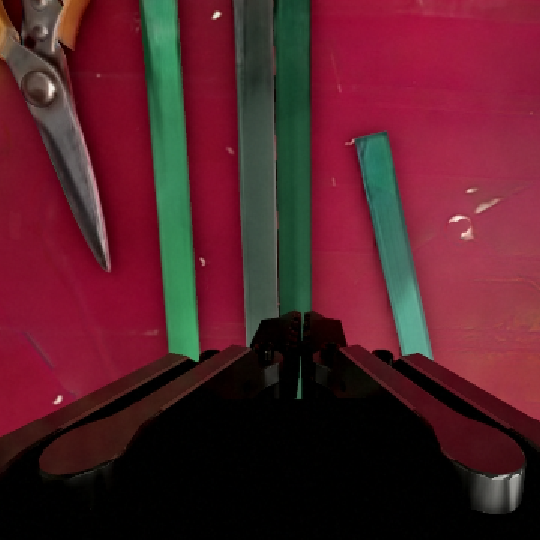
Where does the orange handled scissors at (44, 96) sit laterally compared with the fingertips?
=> Left 11.5cm
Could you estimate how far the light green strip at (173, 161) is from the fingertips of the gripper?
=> ~9.7cm
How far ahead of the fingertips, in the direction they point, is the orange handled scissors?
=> ~0.6cm
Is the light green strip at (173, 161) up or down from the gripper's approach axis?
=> Up
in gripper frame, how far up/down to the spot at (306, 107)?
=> Up 9.7cm
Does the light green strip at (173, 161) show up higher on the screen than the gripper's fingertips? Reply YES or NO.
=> YES
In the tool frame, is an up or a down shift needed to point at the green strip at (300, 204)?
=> Up
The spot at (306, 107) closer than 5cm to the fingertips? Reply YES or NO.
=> NO
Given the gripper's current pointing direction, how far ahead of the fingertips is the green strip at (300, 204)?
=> ~1.5cm
